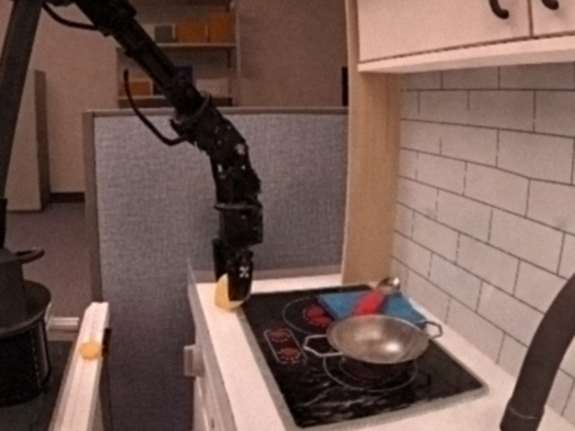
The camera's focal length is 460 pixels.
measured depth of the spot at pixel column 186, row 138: 47 cm
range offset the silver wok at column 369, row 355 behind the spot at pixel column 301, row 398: 7 cm
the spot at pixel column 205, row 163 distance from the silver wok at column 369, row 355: 37 cm
